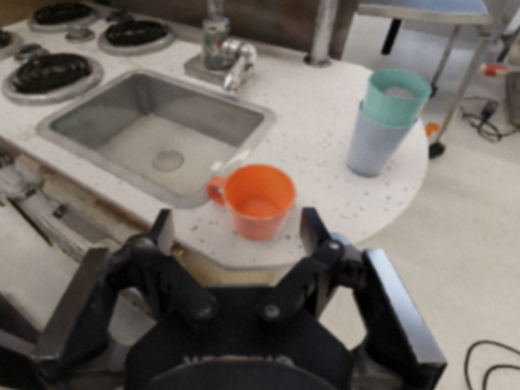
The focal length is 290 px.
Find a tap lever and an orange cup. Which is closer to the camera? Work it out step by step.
Tap lever: at (241, 58), depth ≈ 37.3 cm
Orange cup: at (257, 195), depth ≈ 26.3 cm
Depths: 26.3 < 37.3
Closer to the camera: orange cup
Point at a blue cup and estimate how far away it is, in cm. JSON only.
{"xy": [363, 154], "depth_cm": 26.7}
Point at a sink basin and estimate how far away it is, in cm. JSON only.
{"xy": [125, 125], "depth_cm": 44.9}
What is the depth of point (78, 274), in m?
0.129
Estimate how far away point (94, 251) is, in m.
0.144
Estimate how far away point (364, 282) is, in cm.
14.3
